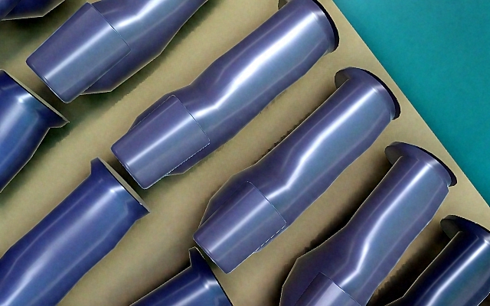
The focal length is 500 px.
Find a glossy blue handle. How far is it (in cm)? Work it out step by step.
Position in the image: (69, 257)
Endpoints: (40, 220), (89, 270)
Apparent size = sqrt((89 - 40)^2 + (270 - 220)^2) = 70 px
Physical size ≈ 2.4 cm
Distance from the camera = focal length * physical size / apparent size = 500 * 2.4 / 70 = 17.1 cm
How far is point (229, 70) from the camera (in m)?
0.176
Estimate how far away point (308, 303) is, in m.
0.181
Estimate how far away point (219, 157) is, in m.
0.211
